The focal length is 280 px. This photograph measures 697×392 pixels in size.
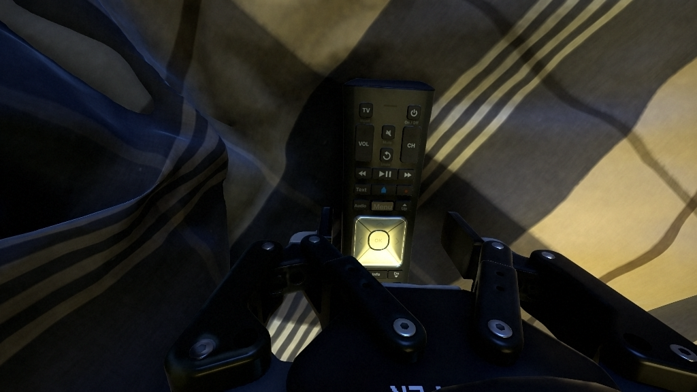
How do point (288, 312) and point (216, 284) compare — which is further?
point (288, 312)

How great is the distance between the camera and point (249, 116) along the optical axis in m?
0.155

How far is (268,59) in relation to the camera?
5.80 inches

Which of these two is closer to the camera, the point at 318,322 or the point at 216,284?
the point at 216,284

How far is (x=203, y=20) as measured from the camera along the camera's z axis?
14.0 centimetres

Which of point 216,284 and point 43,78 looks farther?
point 216,284

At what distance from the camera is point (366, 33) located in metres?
0.153

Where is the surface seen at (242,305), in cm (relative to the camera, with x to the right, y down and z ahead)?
(-3.1, 3.2, 8.2)

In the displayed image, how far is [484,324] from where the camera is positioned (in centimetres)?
7.5

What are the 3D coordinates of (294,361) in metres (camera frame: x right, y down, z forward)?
(-0.014, 0.042, 0.072)

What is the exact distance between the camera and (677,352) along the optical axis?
7.4 cm

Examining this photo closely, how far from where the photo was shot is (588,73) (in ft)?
0.542

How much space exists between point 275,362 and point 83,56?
12.8 centimetres

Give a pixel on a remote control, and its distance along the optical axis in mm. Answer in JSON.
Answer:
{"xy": [380, 194], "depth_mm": 166}

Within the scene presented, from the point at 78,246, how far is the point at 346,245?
0.126 meters

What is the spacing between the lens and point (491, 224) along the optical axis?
0.594 ft

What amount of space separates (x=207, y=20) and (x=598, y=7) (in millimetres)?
199
